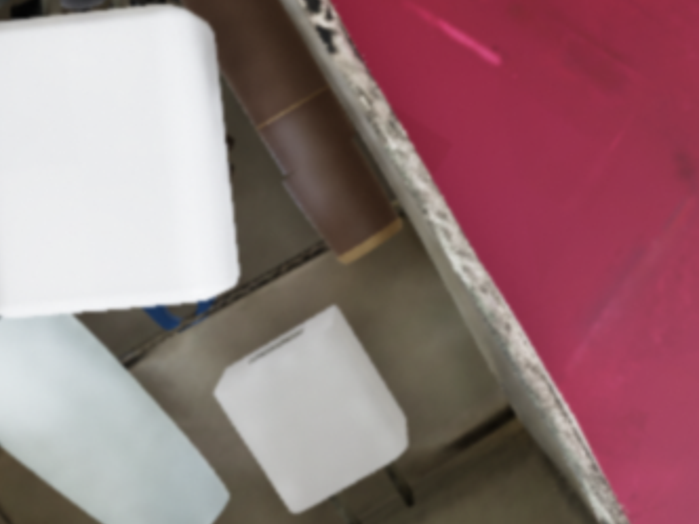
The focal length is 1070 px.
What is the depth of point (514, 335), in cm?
15.7
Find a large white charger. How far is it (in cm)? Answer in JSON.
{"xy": [97, 142], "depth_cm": 17.7}
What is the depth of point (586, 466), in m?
0.16
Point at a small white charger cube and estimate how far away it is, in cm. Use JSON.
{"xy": [297, 402], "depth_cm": 20.1}
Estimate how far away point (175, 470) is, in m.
0.21
